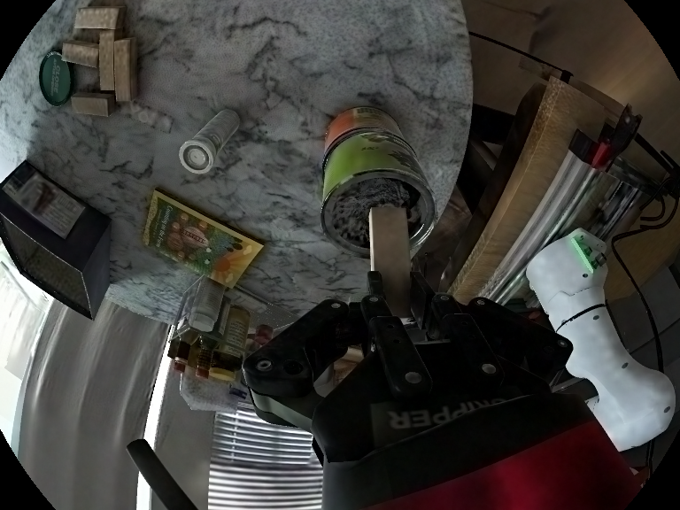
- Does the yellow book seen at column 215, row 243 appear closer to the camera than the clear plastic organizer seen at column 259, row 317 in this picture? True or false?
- true
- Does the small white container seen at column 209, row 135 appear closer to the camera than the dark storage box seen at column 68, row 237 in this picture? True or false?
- true
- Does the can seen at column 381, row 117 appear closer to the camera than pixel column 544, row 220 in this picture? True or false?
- true
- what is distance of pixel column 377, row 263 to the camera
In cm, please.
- 16.7 centimeters
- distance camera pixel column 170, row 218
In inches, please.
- 13.5 inches
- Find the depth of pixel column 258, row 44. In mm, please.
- 186 millimeters
